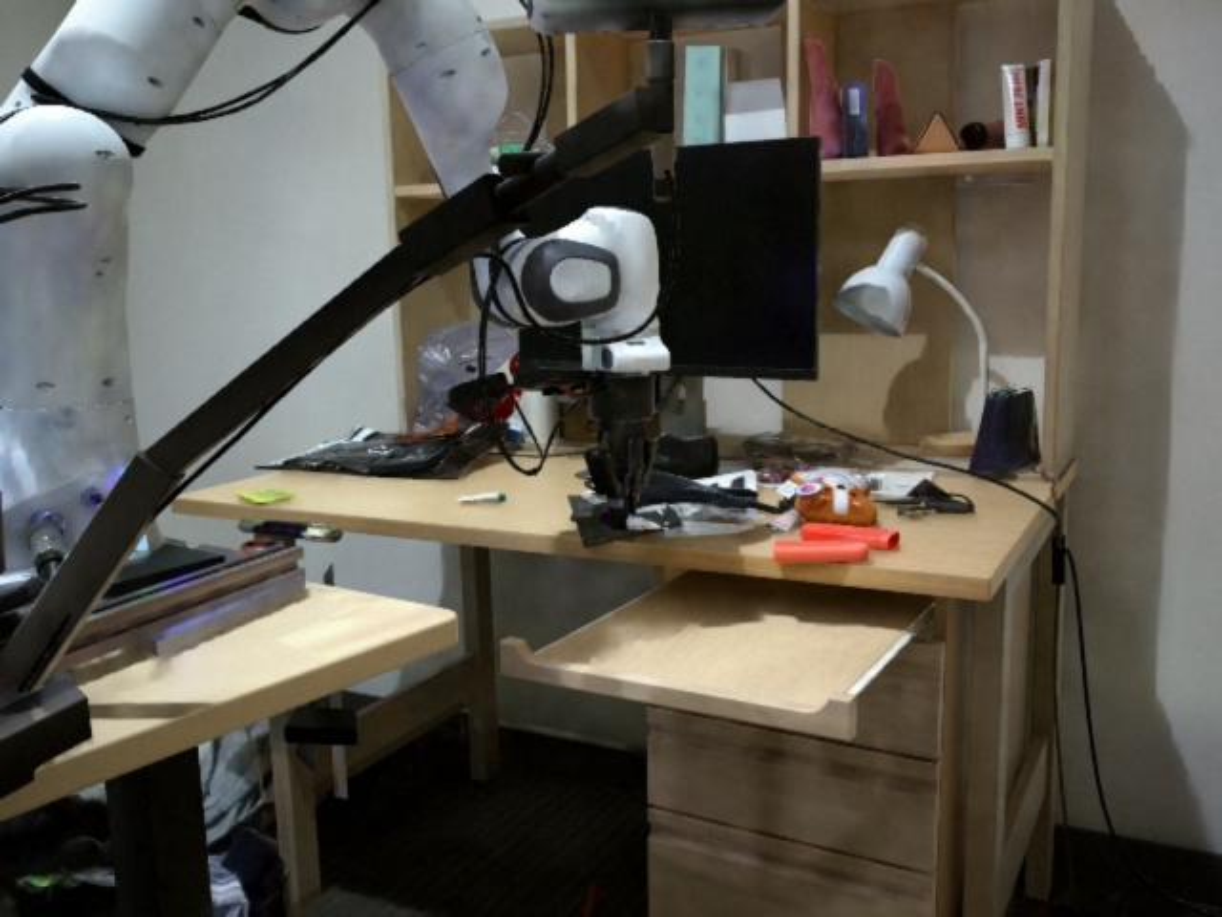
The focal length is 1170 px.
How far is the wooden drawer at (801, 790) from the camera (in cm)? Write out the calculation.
Real span ≈ 38.4 cm
Edge pixels: (647, 762), (939, 815)
Apparent span = √((939 - 647)² + (815 - 762)²) = 297 px
Distance from the camera = focal length × real span / apparent span = 1170 × 38.4 / 297 = 151.3 cm
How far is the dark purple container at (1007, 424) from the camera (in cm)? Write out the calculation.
Real span ≈ 13.8 cm
Edge pixels: (1003, 475), (1011, 387)
Apparent span = √((1011 - 1003)² + (475 - 387)²) = 88 px
Distance from the camera = focal length × real span / apparent span = 1170 × 13.8 / 88 = 183.5 cm
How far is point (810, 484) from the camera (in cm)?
148.7
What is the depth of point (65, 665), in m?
0.814
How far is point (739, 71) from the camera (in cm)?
201.3
